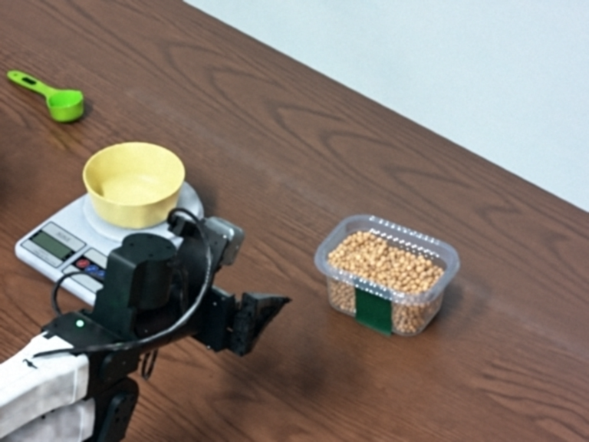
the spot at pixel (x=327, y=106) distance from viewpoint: 3.09 m
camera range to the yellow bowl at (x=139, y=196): 2.87 m
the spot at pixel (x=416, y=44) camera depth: 3.00 m
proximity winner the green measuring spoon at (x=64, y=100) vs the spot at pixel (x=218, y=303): the spot at pixel (x=218, y=303)
